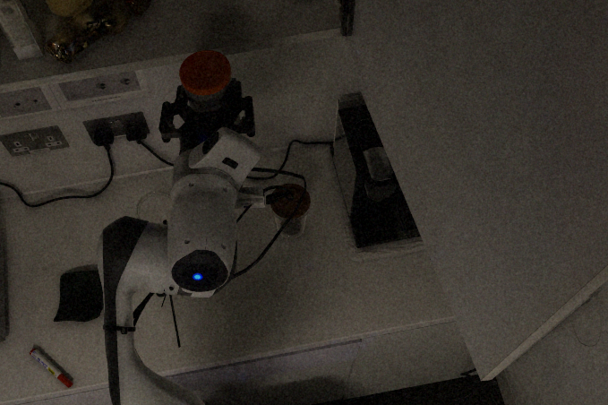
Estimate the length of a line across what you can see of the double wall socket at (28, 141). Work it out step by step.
True size ~ 14.4 cm
Edge pixels: (4, 146), (63, 136)
Size in pixels = sqrt((63 - 4)**2 + (146 - 136)**2) = 60 px
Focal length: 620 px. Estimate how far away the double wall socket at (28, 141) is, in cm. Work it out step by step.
Distance from the camera = focal length * true size / size in pixels = 620 * 14.4 / 60 = 148.8 cm
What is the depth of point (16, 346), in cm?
152.7
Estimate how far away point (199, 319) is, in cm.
153.7
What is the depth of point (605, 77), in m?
0.42
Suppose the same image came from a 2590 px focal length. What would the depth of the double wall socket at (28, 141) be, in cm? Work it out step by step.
Distance from the camera = focal length * true size / size in pixels = 2590 * 14.4 / 60 = 621.6 cm
